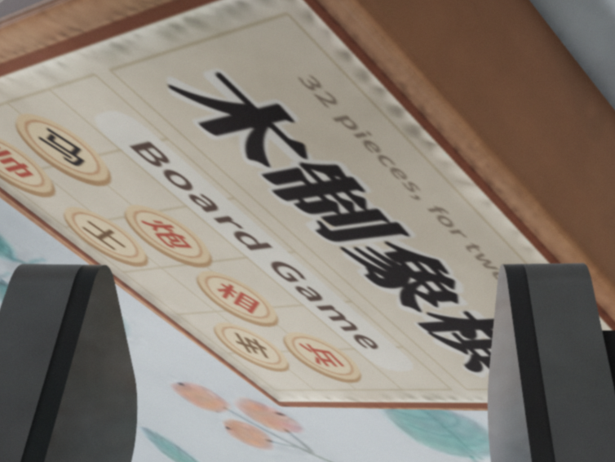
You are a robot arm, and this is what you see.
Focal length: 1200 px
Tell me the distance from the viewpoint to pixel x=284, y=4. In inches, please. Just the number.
5.4
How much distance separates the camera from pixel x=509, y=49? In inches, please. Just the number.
5.9
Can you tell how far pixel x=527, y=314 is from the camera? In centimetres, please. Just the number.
9.0
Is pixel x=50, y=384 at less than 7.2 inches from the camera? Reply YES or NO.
YES.
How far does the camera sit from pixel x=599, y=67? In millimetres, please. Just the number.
159
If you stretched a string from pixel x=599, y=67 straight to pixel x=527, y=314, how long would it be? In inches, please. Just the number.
3.1
